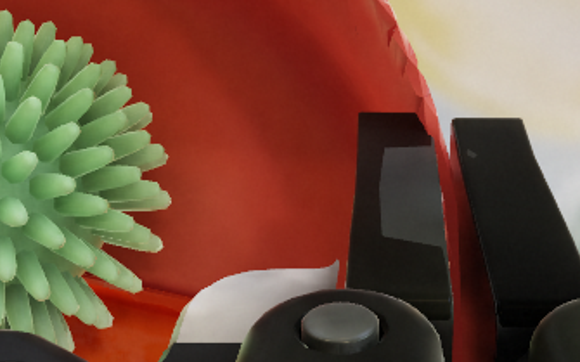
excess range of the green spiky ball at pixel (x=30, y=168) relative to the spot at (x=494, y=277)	4.1 cm.
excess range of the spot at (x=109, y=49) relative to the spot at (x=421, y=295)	8.7 cm.
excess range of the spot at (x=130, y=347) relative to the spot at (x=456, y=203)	6.5 cm.
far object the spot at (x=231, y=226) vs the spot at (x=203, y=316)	The spot at (x=231, y=226).
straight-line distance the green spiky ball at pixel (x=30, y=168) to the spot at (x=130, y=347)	5.2 cm.
